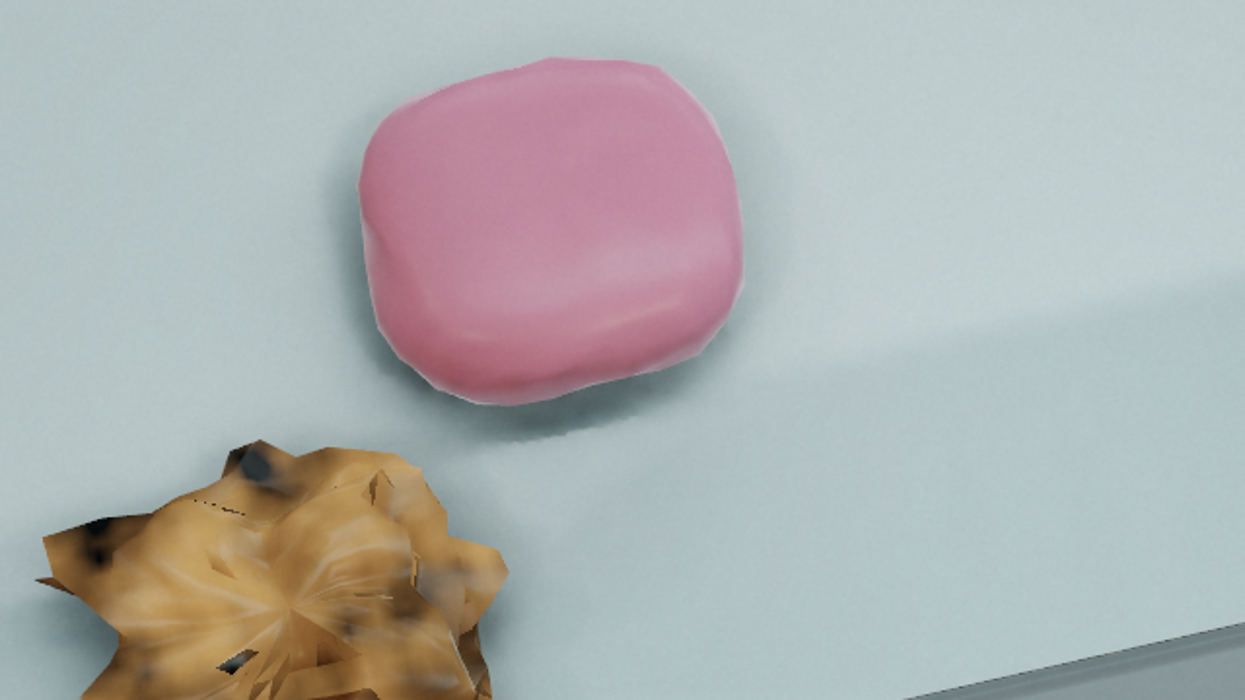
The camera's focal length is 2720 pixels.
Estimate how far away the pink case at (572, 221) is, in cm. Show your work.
Actual size: about 8.4 cm
Edges: (367, 275), (735, 179)
Size in the image = sqrt((735 - 367)^2 + (275 - 179)^2) = 380 px
Depth = focal length * actual size / size in the image = 2720 * 8.4 / 380 = 60.1 cm
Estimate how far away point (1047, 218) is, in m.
0.634
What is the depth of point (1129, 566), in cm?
59.9
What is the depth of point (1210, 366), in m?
0.619
